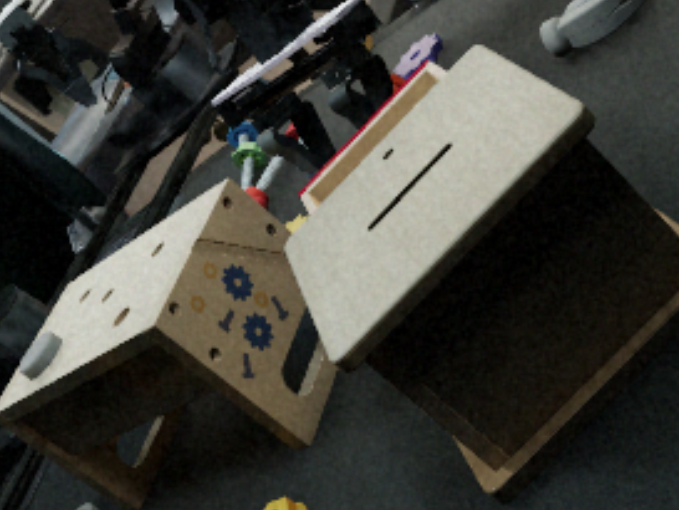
**Report the point-to-point distance between the hammer seen at <600, 1> and the spot at <341, 262>. Round it. Tell me briefly.**
About 31 centimetres, straight-line.

**Report the point-to-point distance between the spot at <152, 456> and the spot at <431, 282>. Round it. Tell me briefly.**
About 43 centimetres, straight-line.

**Report the point-to-point distance between the spot at <565, 344> and the spot at <443, 148>. Round it. Tell me briefly.**
About 11 centimetres, straight-line.

**Report the point-to-point distance between the spot at <264, 282> and the spot at <503, 429>. Round it. Tell me briefly.**
About 24 centimetres, straight-line.

